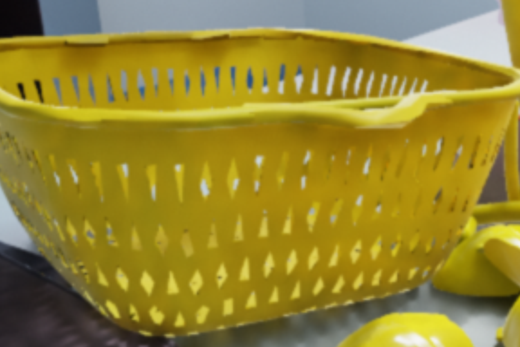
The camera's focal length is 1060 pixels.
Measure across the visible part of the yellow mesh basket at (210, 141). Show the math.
True size ≈ 14.5 cm
Opposite edges: (0, 187), (487, 175)
Size in pixels = √((487 - 0)² + (187 - 175)²) = 487 px
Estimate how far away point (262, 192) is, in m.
0.280
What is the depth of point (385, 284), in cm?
32.7
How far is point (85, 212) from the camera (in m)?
0.274
